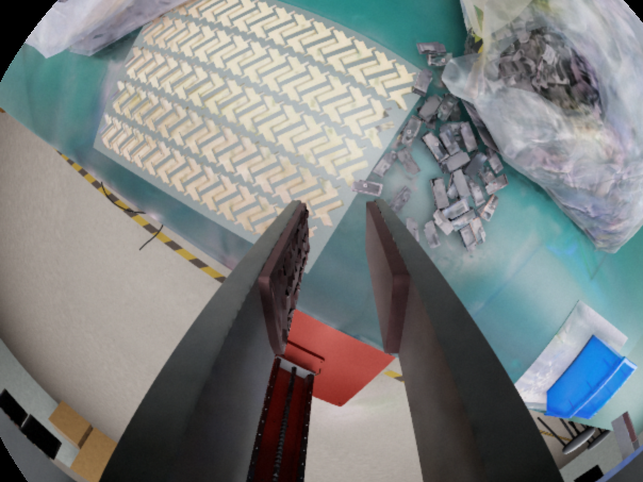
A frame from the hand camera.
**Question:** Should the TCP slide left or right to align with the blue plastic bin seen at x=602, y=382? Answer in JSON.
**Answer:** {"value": "right"}

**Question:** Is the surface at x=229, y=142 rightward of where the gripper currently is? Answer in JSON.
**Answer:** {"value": false}

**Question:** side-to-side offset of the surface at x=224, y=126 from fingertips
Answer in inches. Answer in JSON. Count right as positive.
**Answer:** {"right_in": -3.3}

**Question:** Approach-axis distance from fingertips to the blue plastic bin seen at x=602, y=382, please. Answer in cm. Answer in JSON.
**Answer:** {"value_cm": 1.0}

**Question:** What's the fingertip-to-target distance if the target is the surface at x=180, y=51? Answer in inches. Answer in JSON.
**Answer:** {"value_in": 7.9}

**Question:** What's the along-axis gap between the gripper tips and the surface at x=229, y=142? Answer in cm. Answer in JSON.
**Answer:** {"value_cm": 9.6}

